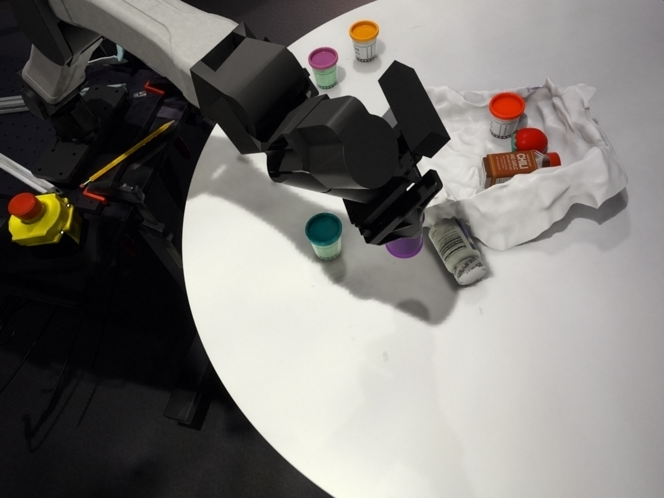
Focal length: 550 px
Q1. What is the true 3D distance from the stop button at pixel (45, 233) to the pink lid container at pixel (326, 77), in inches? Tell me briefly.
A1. It comes to 19.7 in.

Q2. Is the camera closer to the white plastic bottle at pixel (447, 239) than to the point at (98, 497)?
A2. yes

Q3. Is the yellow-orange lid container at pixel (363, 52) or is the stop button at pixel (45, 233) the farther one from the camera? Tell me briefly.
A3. The yellow-orange lid container is further.

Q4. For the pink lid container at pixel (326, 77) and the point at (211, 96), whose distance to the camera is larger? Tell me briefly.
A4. The pink lid container at pixel (326, 77) is further.

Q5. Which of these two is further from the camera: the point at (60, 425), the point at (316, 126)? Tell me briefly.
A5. The point at (60, 425) is the more distant one.

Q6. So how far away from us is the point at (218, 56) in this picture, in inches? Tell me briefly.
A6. Somewhere near 17.9 in.

